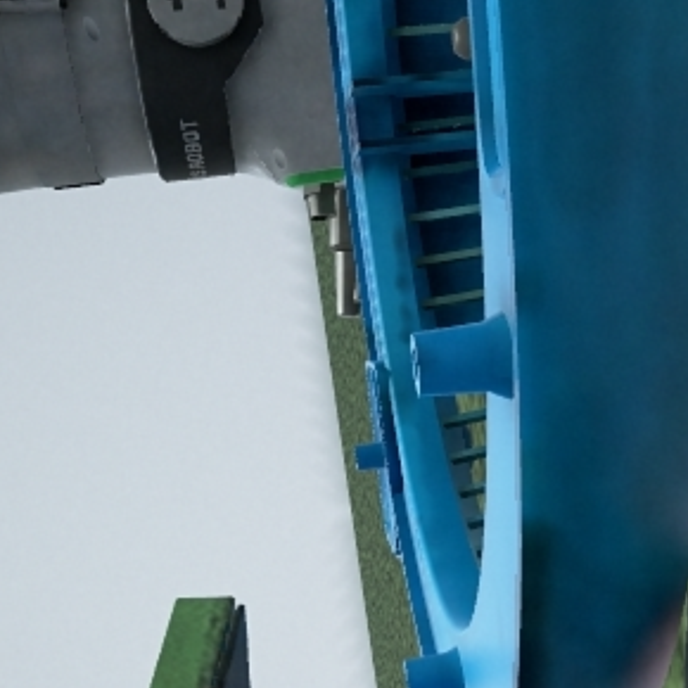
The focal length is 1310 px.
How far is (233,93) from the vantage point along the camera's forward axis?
59.7cm

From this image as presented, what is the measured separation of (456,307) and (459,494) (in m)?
0.071

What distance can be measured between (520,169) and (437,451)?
22.2 centimetres

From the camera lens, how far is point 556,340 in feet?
0.395

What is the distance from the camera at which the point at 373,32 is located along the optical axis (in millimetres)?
370

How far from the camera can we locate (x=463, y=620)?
0.250 m

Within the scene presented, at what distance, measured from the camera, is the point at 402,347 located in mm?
356

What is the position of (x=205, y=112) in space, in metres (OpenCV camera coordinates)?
(-0.060, -0.101, 0.597)

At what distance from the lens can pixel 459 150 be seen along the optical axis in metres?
0.384

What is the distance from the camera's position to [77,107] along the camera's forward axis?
59.2 cm

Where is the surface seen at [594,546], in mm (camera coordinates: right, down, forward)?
(26, 21, 133)

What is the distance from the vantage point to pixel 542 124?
0.114m

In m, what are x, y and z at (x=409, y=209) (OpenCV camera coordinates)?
(0.019, -0.038, 0.376)

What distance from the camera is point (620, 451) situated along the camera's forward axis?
0.127 metres

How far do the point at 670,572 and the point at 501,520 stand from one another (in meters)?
0.028

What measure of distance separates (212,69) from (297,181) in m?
0.067

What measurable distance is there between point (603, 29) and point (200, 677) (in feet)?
0.256
